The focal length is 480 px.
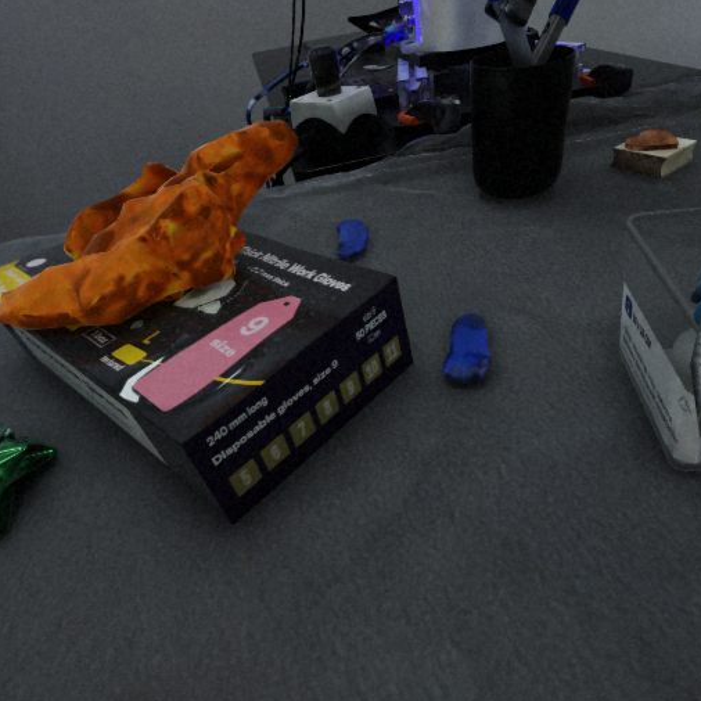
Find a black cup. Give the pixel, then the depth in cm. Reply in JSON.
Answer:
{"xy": [502, 143], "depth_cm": 38.9}

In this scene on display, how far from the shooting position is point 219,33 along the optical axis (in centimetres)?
193.9

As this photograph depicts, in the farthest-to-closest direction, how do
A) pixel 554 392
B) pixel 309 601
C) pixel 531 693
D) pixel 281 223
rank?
pixel 281 223
pixel 554 392
pixel 309 601
pixel 531 693

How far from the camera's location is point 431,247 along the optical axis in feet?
1.258

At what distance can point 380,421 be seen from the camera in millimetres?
246

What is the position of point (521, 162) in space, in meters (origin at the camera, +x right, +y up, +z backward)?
(0.145, 0.156, -0.393)

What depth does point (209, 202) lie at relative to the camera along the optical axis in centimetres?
24.7

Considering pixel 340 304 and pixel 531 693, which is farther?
pixel 340 304

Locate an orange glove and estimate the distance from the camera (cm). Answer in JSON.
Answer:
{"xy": [104, 241], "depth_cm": 26.5}

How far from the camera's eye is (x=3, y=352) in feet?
1.218

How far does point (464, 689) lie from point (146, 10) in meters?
2.303

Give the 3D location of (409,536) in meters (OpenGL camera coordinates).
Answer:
(0.026, -0.078, -0.194)

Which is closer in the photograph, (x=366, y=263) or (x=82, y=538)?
(x=82, y=538)

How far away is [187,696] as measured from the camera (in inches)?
6.50

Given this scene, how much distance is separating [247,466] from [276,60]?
1383mm

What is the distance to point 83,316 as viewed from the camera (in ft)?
0.798

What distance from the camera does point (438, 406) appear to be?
24.7 centimetres

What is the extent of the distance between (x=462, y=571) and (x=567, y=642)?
0.139 feet

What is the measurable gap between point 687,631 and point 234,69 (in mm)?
2292

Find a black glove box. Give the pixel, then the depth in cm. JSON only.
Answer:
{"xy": [259, 406], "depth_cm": 20.4}
